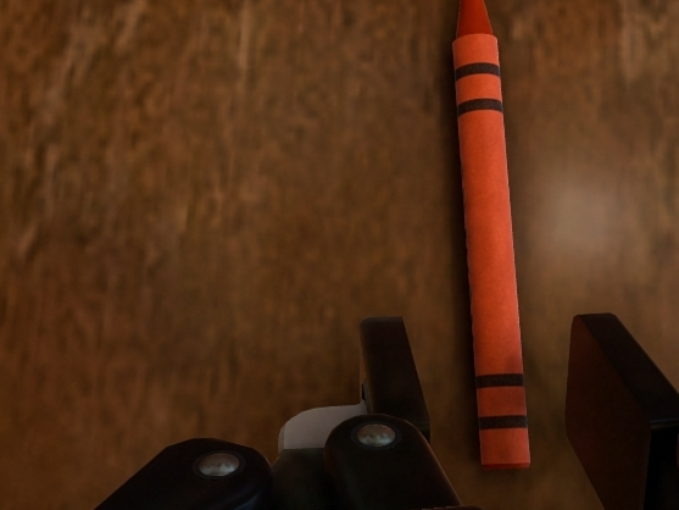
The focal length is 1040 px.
The point at x=205, y=86 sits 19.0 centimeters from the camera.
From the lens, the crayon seen at x=502, y=350 is about 17.3 centimeters away.
Of the point at x=407, y=454 and the point at x=524, y=295, the shallower in depth is the point at x=407, y=454.
From the look of it, the point at x=90, y=83 is 18.9 centimeters from the camera.
The camera depth at the point at x=669, y=320 is 18.4 centimeters.
The camera depth at the point at x=182, y=239 is 18.4 centimeters.
Seen from the camera, the point at x=516, y=417 lies at a depth of 17.2 centimeters.
